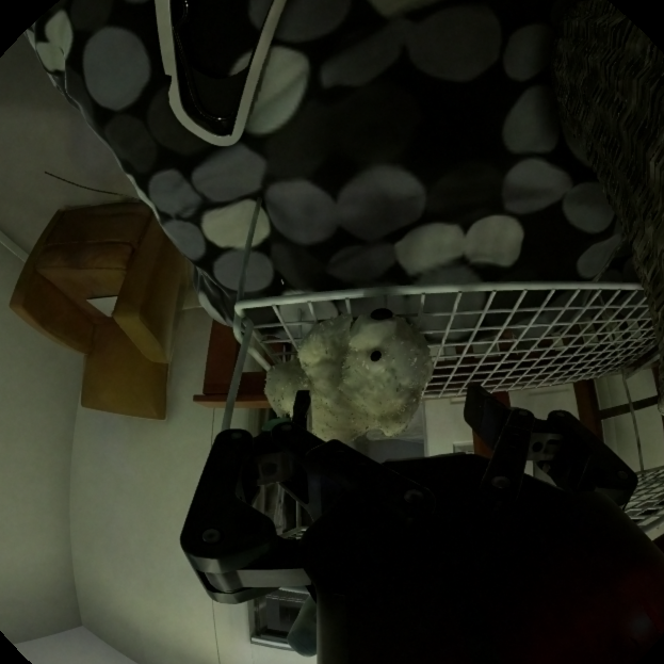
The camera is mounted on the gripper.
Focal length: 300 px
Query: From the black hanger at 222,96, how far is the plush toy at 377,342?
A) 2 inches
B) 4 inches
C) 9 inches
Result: C
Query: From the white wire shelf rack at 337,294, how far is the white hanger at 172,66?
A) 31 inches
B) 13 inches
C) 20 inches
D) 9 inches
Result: D
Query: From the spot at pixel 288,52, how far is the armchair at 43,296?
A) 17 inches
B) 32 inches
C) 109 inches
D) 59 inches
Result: D
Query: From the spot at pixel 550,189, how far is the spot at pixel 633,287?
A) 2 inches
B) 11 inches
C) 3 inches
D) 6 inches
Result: D
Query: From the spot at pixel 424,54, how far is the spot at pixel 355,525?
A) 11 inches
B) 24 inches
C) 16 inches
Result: A
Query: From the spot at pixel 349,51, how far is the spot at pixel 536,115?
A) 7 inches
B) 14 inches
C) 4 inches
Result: A
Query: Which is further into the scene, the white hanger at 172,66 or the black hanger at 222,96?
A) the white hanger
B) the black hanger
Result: B
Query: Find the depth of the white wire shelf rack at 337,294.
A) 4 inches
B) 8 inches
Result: B
